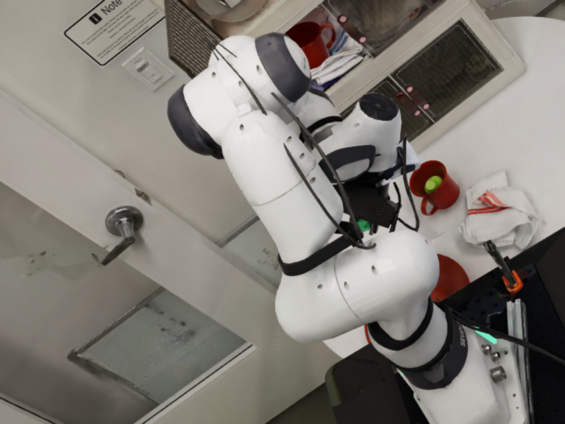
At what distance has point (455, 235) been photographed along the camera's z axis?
2470 millimetres

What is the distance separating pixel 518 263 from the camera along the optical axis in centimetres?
195.8

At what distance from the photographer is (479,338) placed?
70.11 inches

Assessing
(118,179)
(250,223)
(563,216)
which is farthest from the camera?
(250,223)

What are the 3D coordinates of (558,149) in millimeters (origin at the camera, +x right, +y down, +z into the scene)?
(590, -133, 2413)

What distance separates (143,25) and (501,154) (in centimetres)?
86.1

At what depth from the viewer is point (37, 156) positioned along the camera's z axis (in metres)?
2.557

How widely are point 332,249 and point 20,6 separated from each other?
1221 mm

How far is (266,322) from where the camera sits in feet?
10.404

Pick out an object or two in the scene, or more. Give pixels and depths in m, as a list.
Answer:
- red striped towel (502, 226): 2.354 m
- red mug (438, 199): 2.483 m

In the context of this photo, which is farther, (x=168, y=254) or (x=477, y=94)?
(x=168, y=254)

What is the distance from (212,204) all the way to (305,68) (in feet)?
4.870

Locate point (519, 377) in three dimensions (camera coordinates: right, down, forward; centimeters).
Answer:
(37.5, 26.2, 179.0)

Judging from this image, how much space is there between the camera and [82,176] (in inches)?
103.59

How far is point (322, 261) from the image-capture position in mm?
1563

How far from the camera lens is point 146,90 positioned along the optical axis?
271.4cm

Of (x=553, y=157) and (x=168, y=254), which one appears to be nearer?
(x=553, y=157)

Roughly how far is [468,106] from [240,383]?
1.187m
